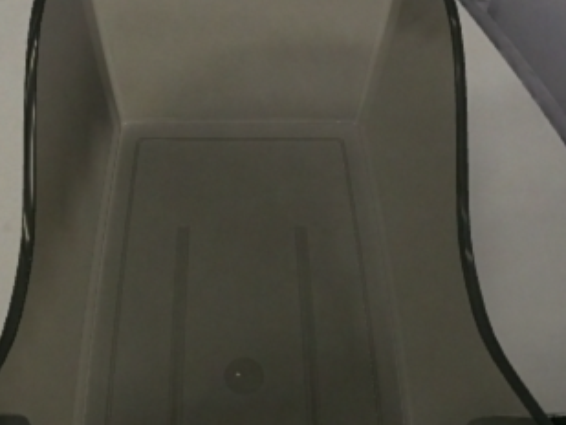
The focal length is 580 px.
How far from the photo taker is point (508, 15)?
0.26 m

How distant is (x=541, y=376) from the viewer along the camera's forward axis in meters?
0.13

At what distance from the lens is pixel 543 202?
0.535ft

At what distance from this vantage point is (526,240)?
6.08 inches

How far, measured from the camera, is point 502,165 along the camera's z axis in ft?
0.56

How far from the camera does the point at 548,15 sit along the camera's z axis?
0.751ft

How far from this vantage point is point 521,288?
145mm

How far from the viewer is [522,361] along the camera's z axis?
13.3cm
